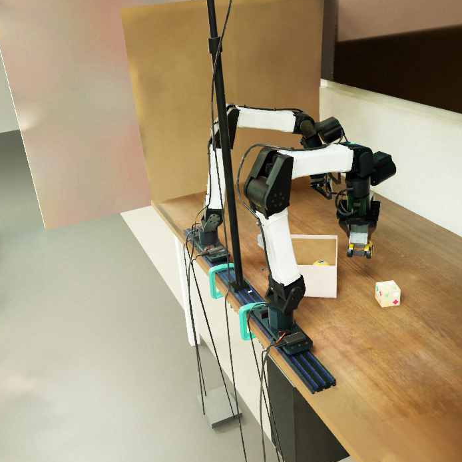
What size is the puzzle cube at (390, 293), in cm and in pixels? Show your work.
Real size ~ 7.0 cm
Edge pixels: (375, 295), (400, 292)
Apparent size = sqrt((400 - 375)**2 + (295 - 292)**2) = 25 px
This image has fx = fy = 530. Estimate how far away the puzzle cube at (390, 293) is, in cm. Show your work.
Distance from the camera = focal length * real size / apparent size = 530 * 7.0 / 25 = 148.4 cm
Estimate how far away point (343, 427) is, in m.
1.075
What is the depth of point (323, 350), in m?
1.293
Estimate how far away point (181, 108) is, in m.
2.130
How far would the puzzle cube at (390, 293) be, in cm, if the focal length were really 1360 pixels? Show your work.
Distance from the camera = focal length * real size / apparent size = 1360 * 7.0 / 25 = 380.8 cm
